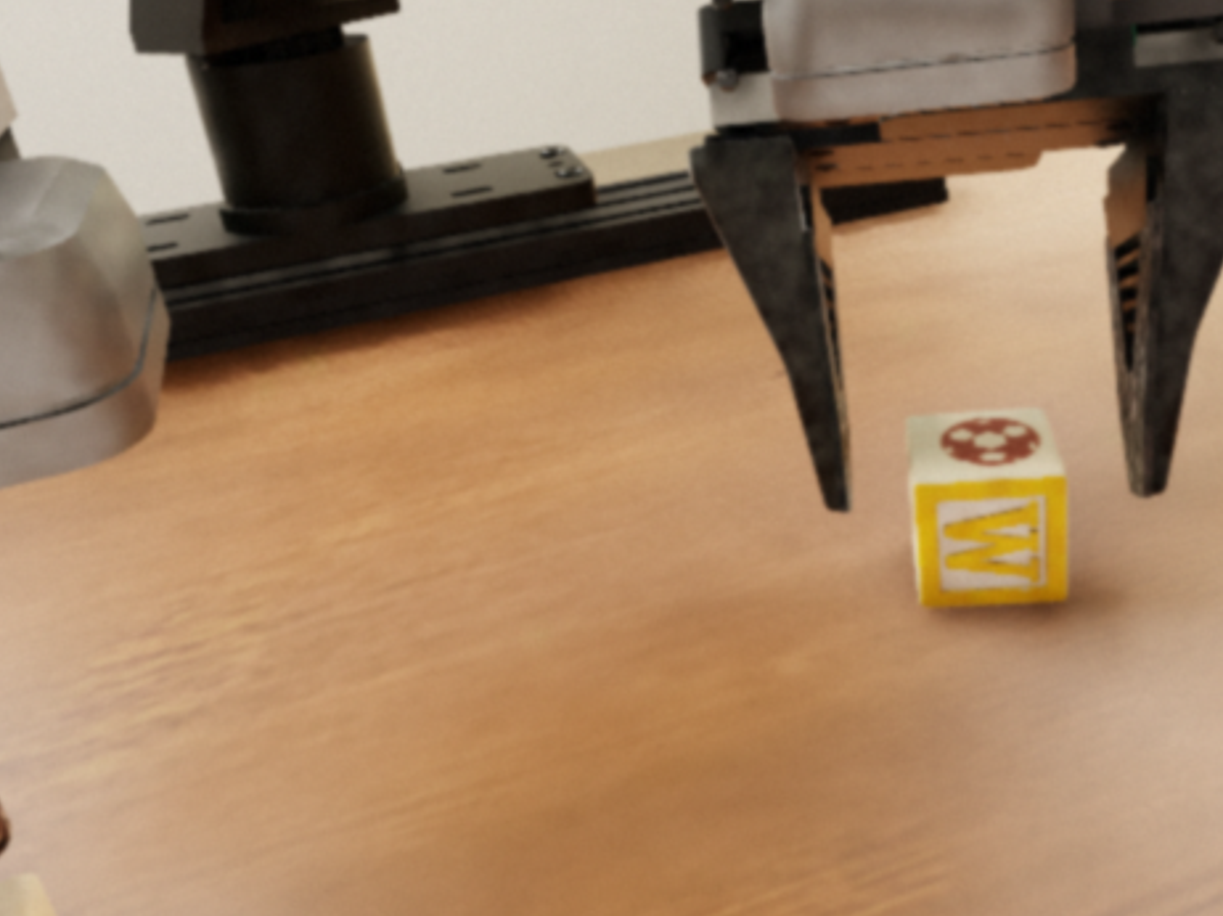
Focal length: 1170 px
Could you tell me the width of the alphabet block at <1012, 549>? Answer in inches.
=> 1.2 inches
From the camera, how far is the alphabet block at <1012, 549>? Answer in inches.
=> 9.2 inches
